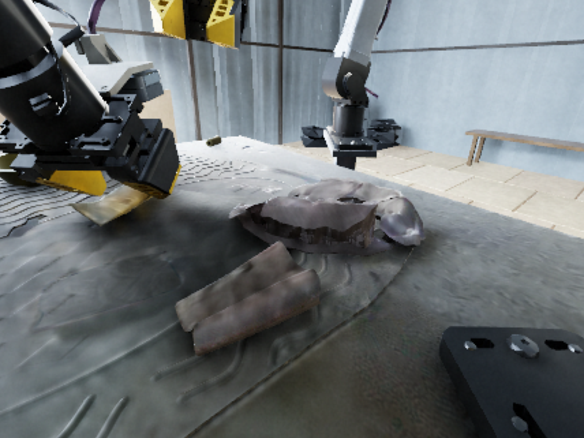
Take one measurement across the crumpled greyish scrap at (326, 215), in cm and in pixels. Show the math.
Real size ≈ 17.0 cm
Endpoints: (230, 210), (421, 220)
Apparent size = √((421 - 230)² + (220 - 210)²) = 191 px
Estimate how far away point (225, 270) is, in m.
0.205
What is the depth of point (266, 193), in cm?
34.0
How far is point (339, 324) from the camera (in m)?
0.163
